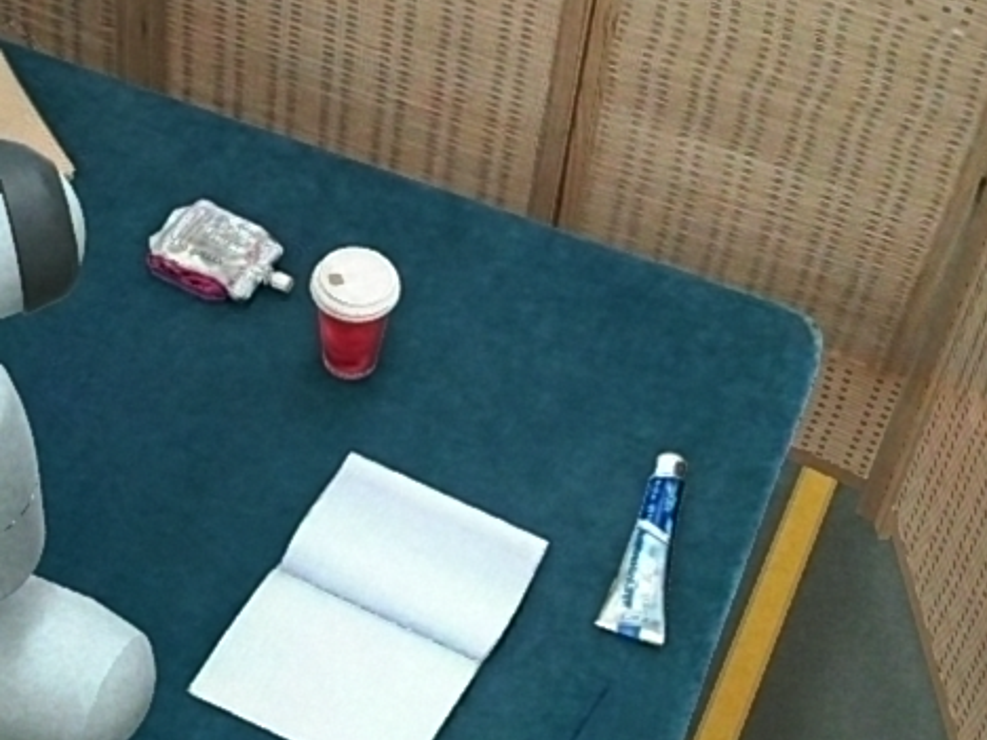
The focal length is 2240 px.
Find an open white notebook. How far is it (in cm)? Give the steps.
Position in the image: (431, 566)
Opposite edges: (280, 561), (470, 681)
Span in the image = sqrt((470 - 280)^2 + (681 - 561)^2) = 225 px
Real span ≈ 20.9 cm
Distance from the camera = focal length * real span / span in the image = 2240 * 20.9 / 225 = 208.1 cm
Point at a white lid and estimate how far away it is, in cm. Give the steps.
Position in the image: (357, 270)
Opposite edges: (310, 285), (398, 285)
Span in the image = 398 - 310 = 88 px
Real span ≈ 8.1 cm
Distance from the camera = focal length * real span / span in the image = 2240 * 8.1 / 88 = 206.2 cm
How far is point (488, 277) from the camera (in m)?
2.281
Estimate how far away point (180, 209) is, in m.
2.242
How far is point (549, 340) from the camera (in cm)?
224.0
